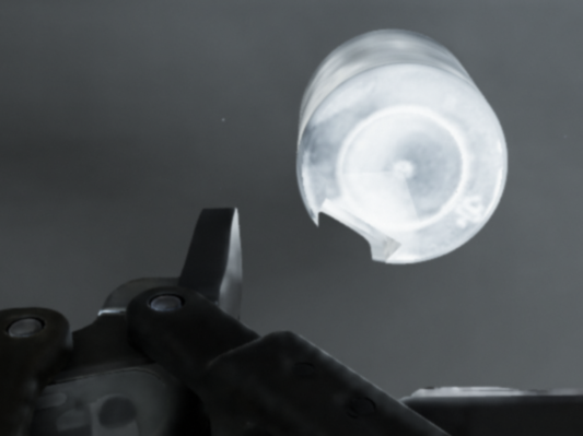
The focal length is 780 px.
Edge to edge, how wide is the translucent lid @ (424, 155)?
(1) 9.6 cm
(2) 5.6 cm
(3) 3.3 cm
2

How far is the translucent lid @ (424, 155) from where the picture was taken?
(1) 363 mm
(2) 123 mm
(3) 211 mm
3

